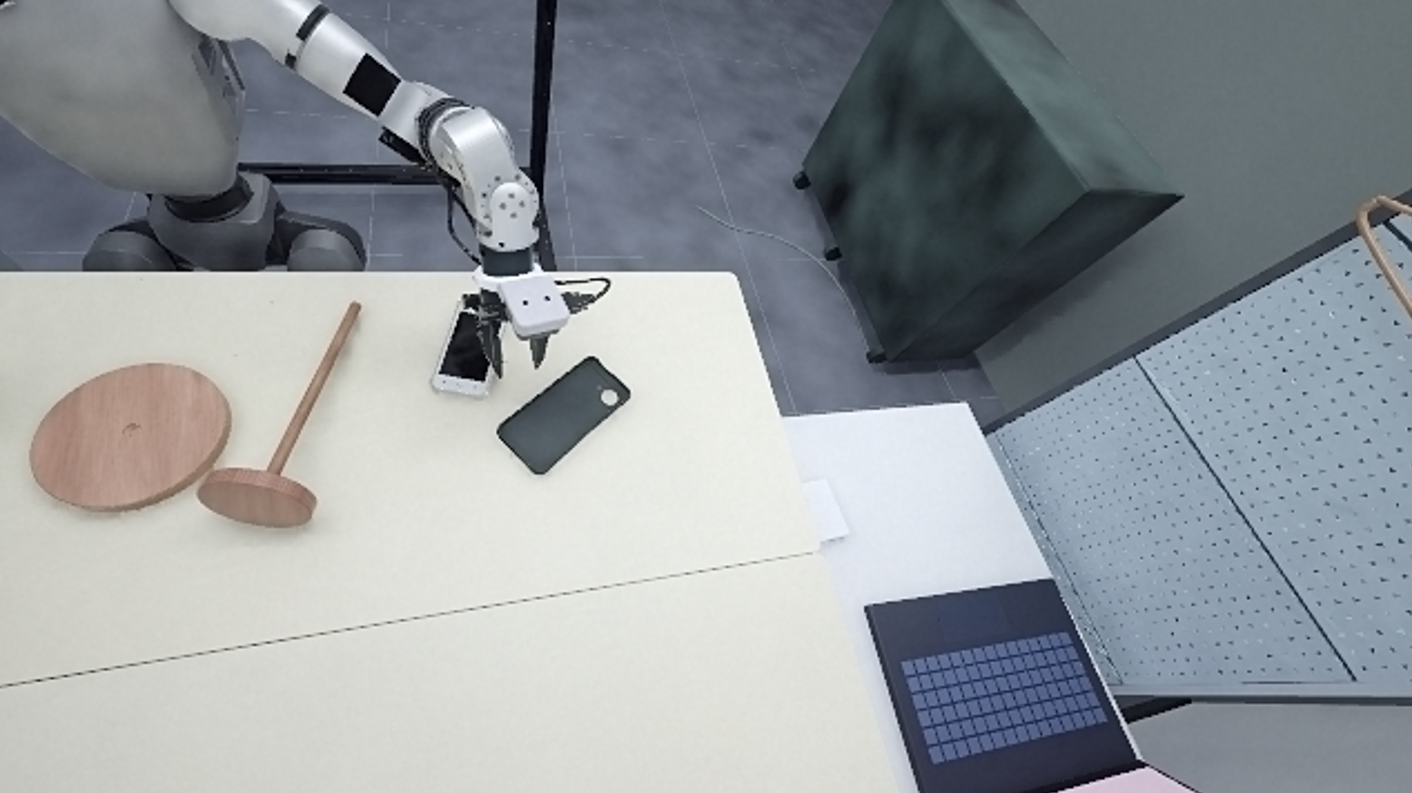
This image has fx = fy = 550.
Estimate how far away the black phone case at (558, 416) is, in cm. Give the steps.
Real size: about 15.3 cm
Edges: (514, 456), (610, 371)
Apparent size = sqrt((610 - 514)^2 + (456 - 371)^2) = 128 px
Distance from the camera = focal length * real size / apparent size = 550 * 15.3 / 128 = 65.7 cm
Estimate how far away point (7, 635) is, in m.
0.434
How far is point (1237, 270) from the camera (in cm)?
126.7
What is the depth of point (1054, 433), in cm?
87.6
